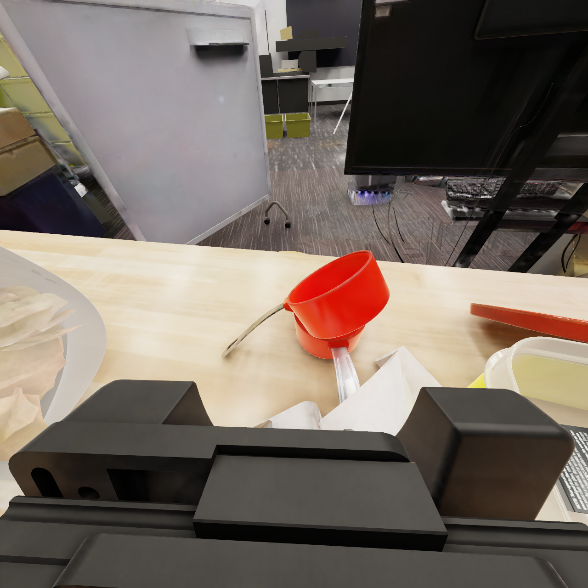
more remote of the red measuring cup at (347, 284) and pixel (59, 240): Pixel (59, 240)
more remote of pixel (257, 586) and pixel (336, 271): Pixel (336, 271)
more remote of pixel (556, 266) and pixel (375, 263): Pixel (556, 266)
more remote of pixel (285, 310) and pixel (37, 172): Pixel (37, 172)
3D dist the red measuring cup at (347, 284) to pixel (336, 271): 0.07 metres
